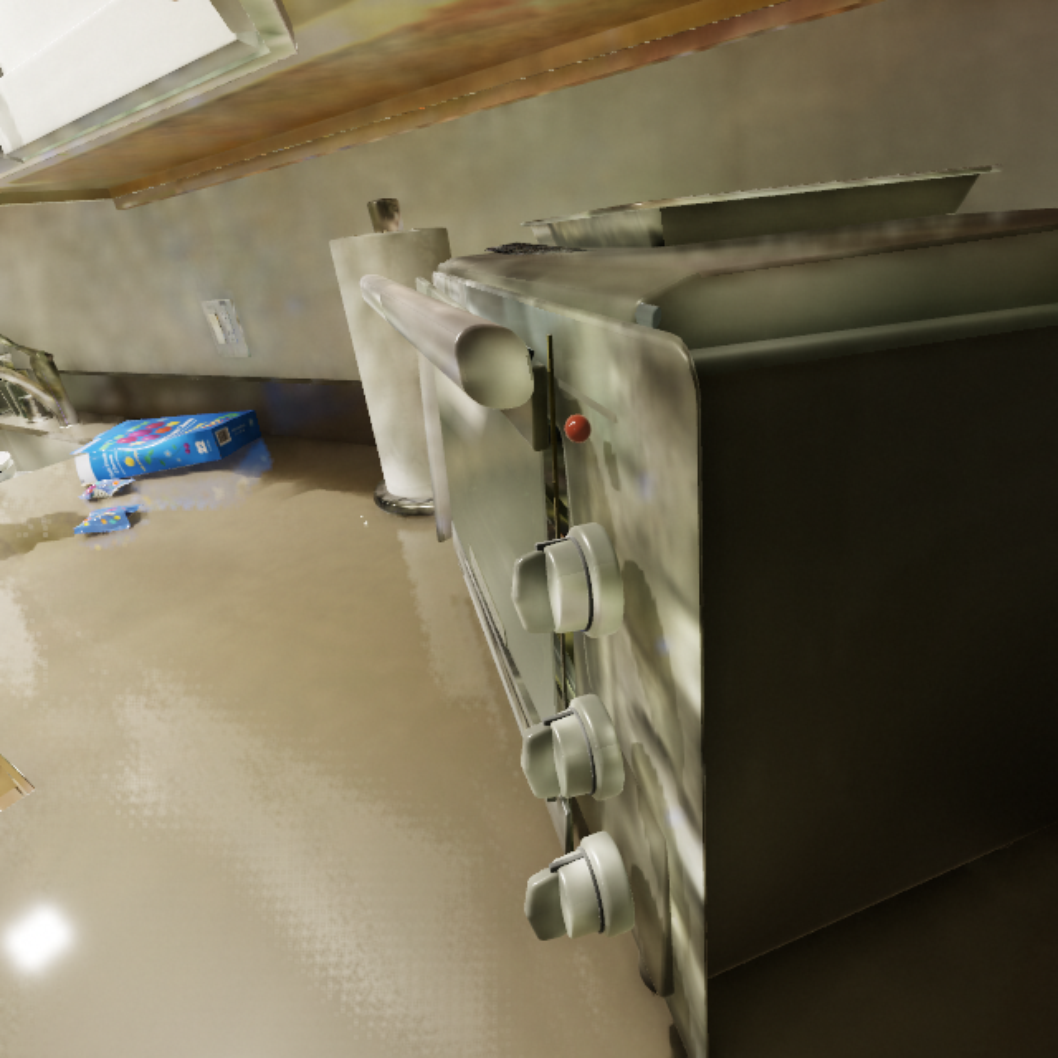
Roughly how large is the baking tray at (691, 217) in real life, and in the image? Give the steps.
Real size ≈ 26.6 cm
Edges: (535, 237), (970, 188)
Size in pixels = √((970 - 535)² + (237 - 188)²) = 438 px
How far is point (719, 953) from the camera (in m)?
0.241
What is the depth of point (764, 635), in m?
0.183
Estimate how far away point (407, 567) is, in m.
0.638
